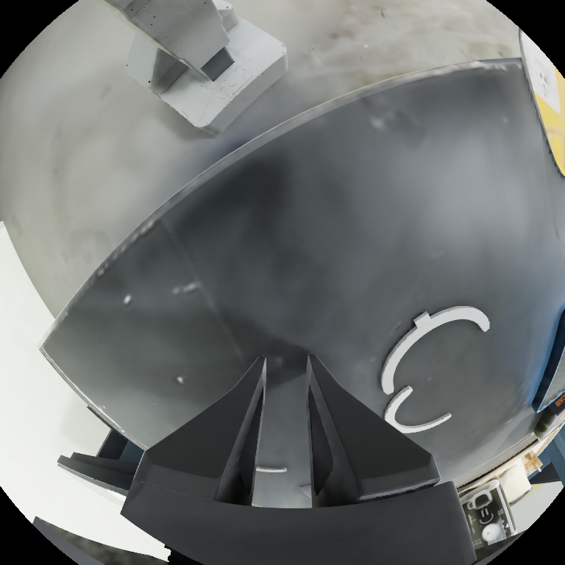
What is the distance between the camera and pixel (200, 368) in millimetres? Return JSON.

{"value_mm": 118}

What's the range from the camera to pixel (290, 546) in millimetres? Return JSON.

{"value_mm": 24}

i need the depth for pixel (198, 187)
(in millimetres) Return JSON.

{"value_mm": 80}

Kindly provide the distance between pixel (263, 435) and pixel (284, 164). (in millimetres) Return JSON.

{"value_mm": 164}

